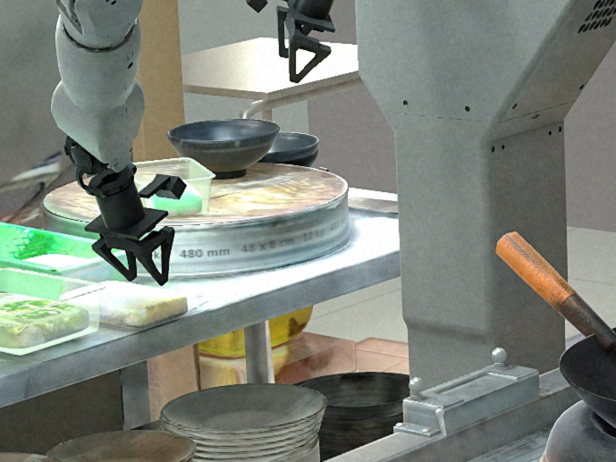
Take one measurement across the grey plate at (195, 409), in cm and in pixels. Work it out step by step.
Real span ≈ 25.1 cm
Edges: (161, 413), (327, 402)
Apparent span = √((327 - 161)² + (413 - 402)²) = 166 px
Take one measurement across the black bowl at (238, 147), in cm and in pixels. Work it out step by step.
Real span ≈ 15.0 cm
Edges: (174, 149), (270, 149)
Apparent span = 270 - 174 = 96 px
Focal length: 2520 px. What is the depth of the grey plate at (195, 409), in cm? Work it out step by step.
Depth = focal length · real span / apparent span = 2520 · 25.1 / 166 = 381.0 cm
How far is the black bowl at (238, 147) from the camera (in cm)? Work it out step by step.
Depth = focal length · real span / apparent span = 2520 · 15.0 / 96 = 393.8 cm
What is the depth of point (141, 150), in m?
5.42
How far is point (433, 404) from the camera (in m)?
2.97
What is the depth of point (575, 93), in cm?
338.4
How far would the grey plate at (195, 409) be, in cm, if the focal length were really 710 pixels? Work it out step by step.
Depth = focal length · real span / apparent span = 710 · 25.1 / 166 = 107.4 cm
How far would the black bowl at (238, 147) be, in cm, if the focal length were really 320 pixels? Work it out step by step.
Depth = focal length · real span / apparent span = 320 · 15.0 / 96 = 50.0 cm
